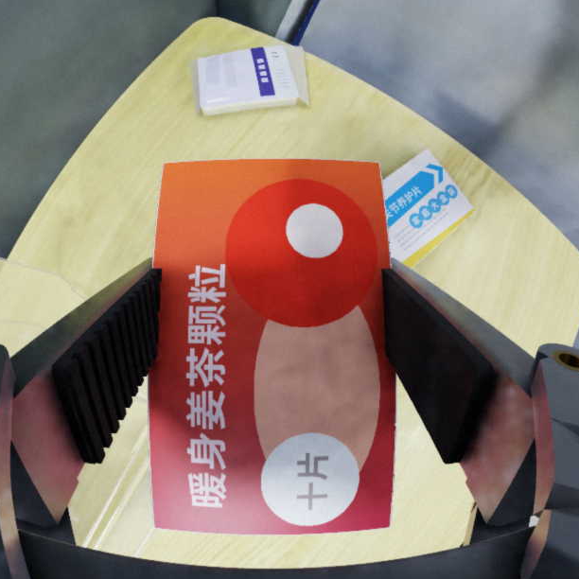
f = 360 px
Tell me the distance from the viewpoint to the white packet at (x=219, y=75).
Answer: about 31.1 centimeters
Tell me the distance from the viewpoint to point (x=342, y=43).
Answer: about 35.4 centimeters
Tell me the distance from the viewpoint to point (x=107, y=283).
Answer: about 30.4 centimeters
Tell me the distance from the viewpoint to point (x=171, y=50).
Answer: about 33.3 centimeters
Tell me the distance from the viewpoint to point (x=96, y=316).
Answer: about 6.1 centimeters
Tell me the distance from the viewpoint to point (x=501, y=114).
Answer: about 33.0 centimeters
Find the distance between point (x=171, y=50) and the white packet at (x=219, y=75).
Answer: about 8.8 centimeters
